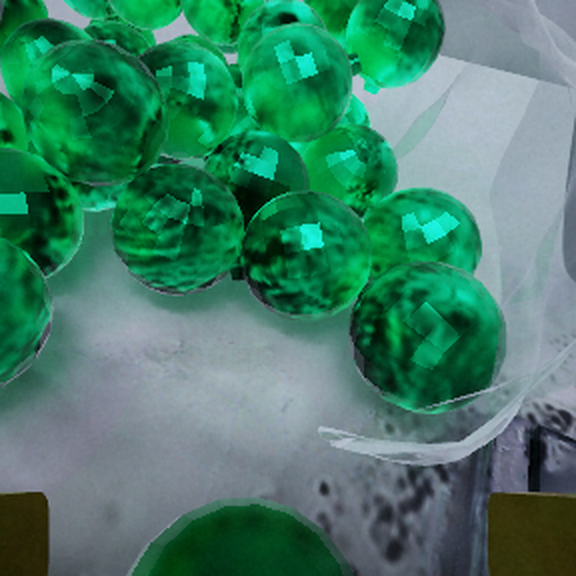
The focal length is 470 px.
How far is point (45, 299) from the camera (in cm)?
14.1
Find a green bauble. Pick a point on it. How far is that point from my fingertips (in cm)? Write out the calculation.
Where the fingertips would meet: pixel (269, 525), depth ~ 7.3 cm
Green bauble: pixel (107, 99), depth ~ 15.1 cm
Ahead = object depth - fingertip depth = 15.1 - 7.3 = 7.8 cm
Right of the fingertips ~ -5.5 cm
Down from the fingertips ~ -9.8 cm
Total distance = sqrt(ahead**2 + right**2 + down**2) = sqrt(7.8**2 + (-5.5)**2 + (-9.8)**2) = 13.7 cm
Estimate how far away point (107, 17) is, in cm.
31.7
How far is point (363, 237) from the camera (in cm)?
16.9
